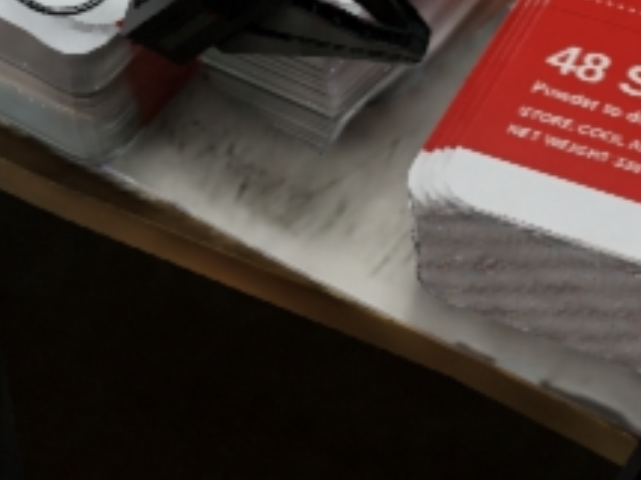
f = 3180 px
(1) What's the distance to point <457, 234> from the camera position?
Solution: 127cm
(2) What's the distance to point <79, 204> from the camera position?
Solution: 137cm
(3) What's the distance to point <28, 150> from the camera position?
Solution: 138cm
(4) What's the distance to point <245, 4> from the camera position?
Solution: 117cm
